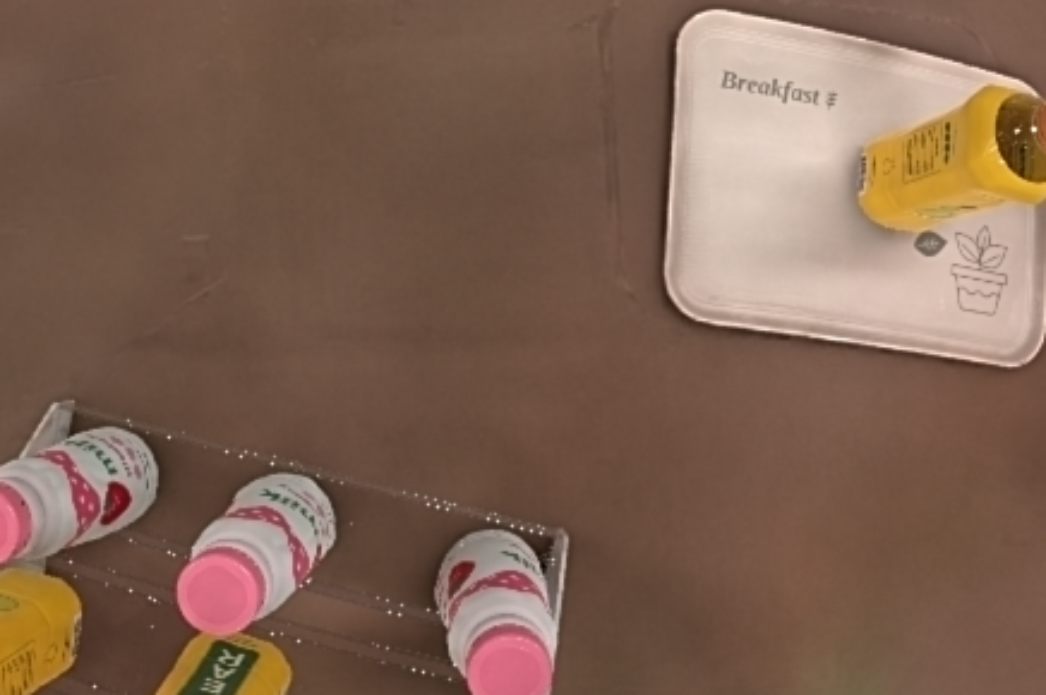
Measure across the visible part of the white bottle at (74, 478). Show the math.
True size: about 6.0 cm
Opposite edges: (62, 443), (95, 539)
Size in the image = sqrt((95 - 62)^2 + (539 - 443)^2) = 102 px
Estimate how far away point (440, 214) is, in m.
0.591
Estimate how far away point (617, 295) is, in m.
0.594
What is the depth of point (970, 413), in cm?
59.7
